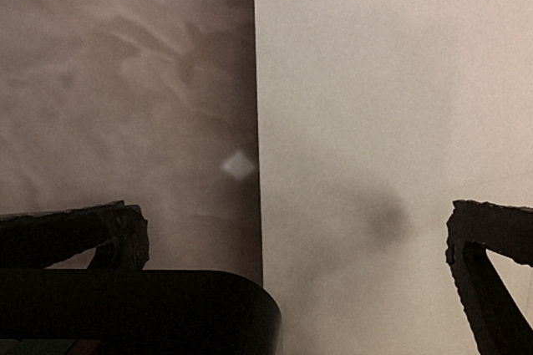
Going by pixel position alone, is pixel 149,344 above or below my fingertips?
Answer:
Below.
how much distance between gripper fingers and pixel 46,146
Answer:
86 mm.
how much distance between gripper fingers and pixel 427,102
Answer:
58 mm.
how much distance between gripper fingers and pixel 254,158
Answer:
38 mm.
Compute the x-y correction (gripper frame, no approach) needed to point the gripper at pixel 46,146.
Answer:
Left by 82 mm, up by 20 mm.
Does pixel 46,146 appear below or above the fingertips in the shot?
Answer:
Above.
